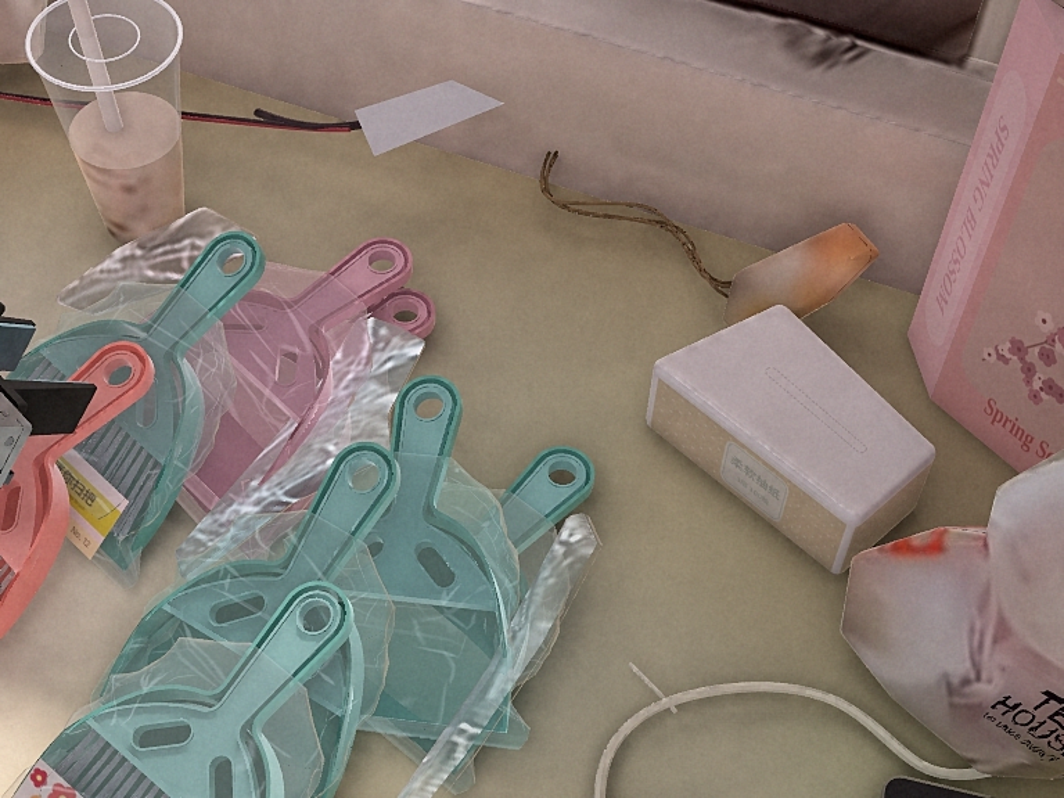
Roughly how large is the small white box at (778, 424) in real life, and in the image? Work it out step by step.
Physical span ~ 15.4 cm
Opposite edges: (693, 343), (890, 529)
Apparent span = sqrt((890 - 693)**2 + (529 - 343)**2) = 271 px
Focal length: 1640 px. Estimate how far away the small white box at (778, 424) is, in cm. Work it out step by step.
Distance = focal length * physical span / apparent span = 1640 * 15.4 / 271 = 93.2 cm
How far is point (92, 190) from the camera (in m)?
1.031
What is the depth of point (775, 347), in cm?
95.3
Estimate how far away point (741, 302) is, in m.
1.005
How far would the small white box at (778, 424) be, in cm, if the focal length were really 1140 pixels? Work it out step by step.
Distance = focal length * physical span / apparent span = 1140 * 15.4 / 271 = 64.8 cm
